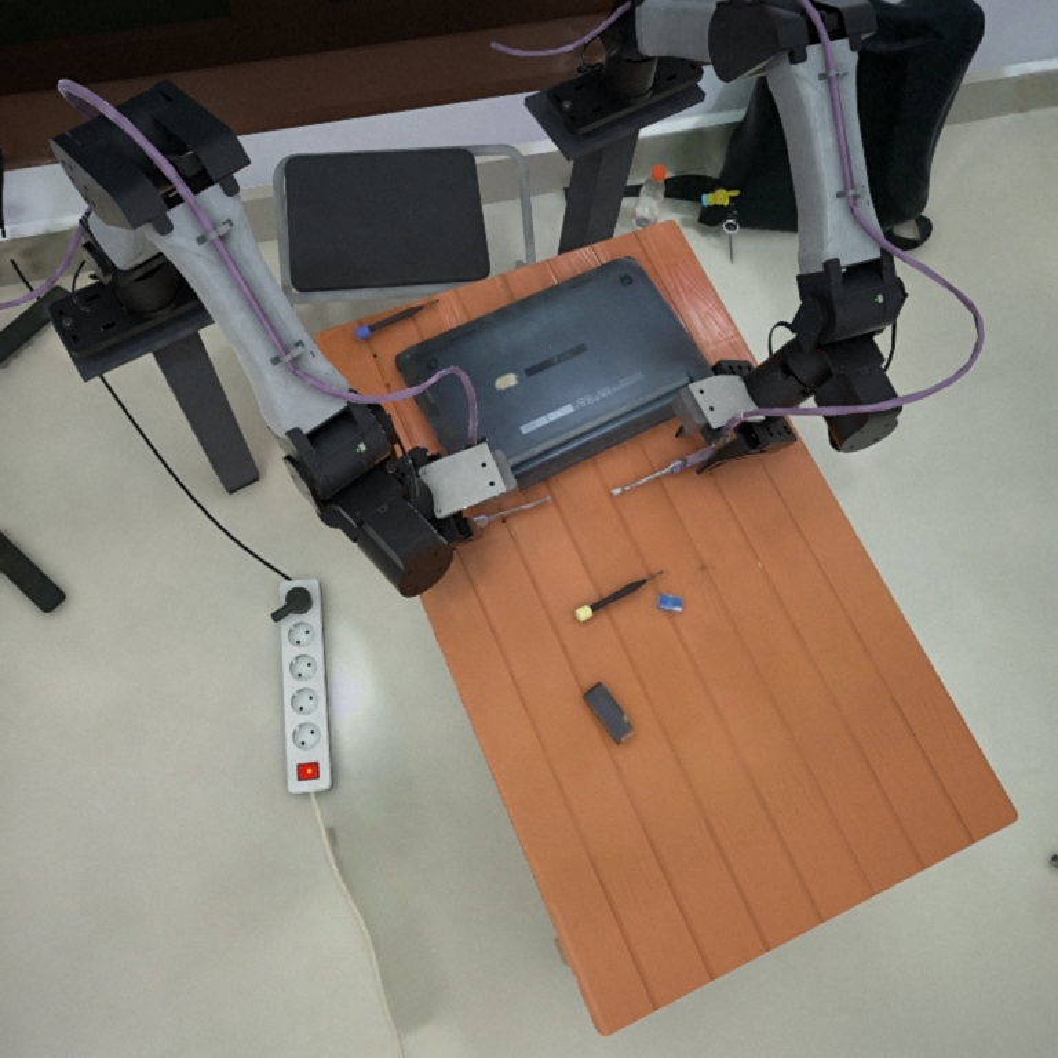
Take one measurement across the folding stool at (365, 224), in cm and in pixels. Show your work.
Actual size ≈ 35.4 cm
Edge pixels: (276, 232), (531, 211)
Size in the image = √((531 - 276)² + (232 - 211)²) = 256 px
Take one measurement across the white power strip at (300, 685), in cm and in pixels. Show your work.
Actual size ≈ 30.1 cm
Edge pixels: (295, 580), (307, 793)
Size in the image = √((307 - 295)² + (793 - 580)²) = 213 px
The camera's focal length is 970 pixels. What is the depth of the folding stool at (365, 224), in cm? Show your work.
Depth = focal length · actual size / size in the image = 970 · 35.4 / 256 = 134.1 cm
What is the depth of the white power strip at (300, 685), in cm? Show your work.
Depth = focal length · actual size / size in the image = 970 · 30.1 / 213 = 137.1 cm
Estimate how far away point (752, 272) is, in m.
1.711
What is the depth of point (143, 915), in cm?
126.0
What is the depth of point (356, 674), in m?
1.396
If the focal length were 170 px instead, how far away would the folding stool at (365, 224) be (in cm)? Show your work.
Depth = focal length · actual size / size in the image = 170 · 35.4 / 256 = 23.5 cm
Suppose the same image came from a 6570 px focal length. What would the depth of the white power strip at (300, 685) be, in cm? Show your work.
Depth = focal length · actual size / size in the image = 6570 · 30.1 / 213 = 928.4 cm
